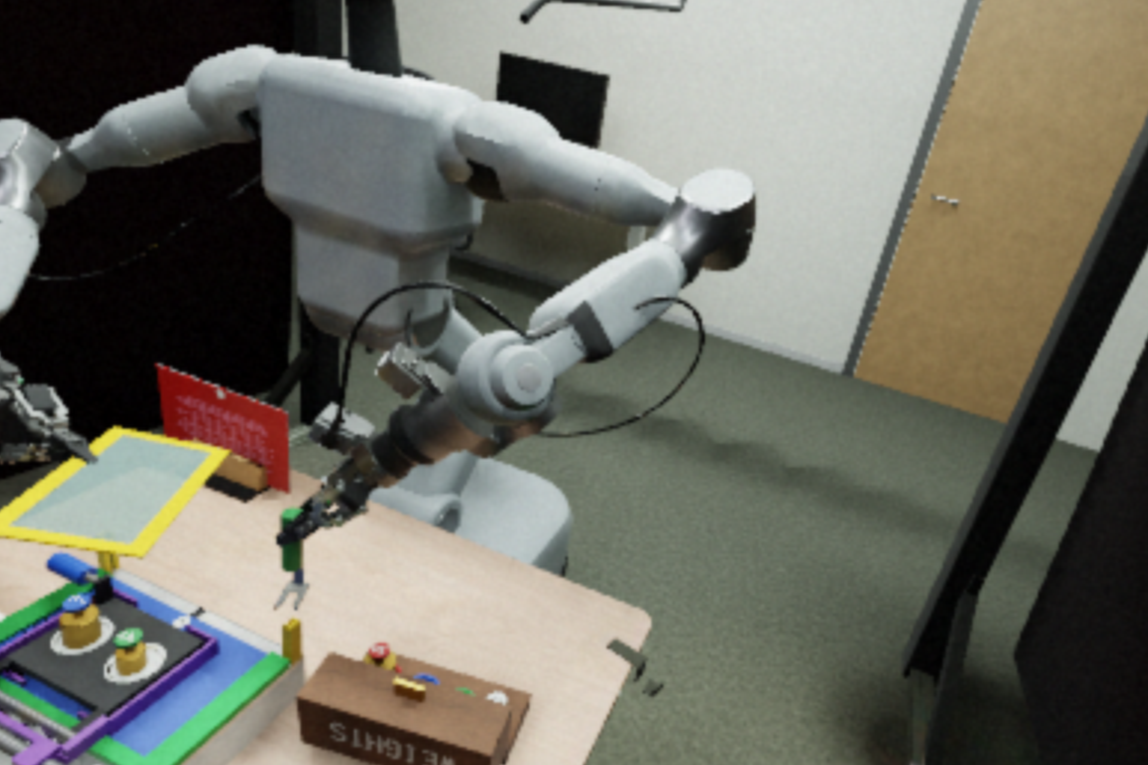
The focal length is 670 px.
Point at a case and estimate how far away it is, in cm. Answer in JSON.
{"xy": [373, 721], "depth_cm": 62.7}
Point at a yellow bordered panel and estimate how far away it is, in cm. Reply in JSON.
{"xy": [96, 516], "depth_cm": 65.6}
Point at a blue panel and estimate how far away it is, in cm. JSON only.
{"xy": [176, 712], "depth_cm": 63.0}
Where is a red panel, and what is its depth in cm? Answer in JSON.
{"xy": [212, 406], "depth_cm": 99.9}
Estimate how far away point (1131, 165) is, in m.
1.251
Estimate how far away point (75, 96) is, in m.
1.421
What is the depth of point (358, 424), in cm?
68.4
